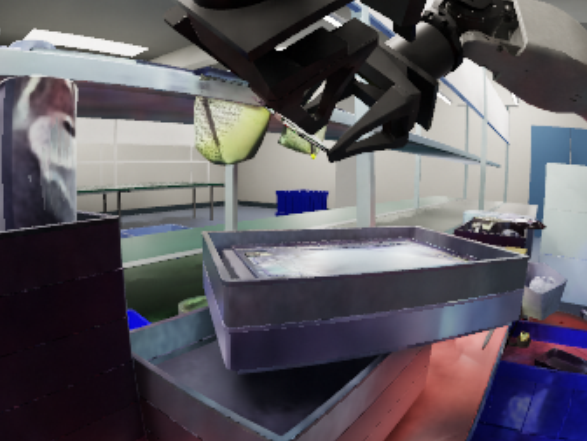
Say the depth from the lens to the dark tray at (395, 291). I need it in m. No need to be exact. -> 0.30
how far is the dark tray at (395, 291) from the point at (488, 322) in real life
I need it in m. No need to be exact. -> 0.13
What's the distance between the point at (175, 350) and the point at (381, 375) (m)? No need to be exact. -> 0.22
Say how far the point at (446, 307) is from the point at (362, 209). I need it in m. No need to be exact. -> 0.75
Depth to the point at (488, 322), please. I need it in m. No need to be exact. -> 0.35
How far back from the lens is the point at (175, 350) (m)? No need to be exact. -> 0.39
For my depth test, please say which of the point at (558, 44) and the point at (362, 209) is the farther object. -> point at (362, 209)
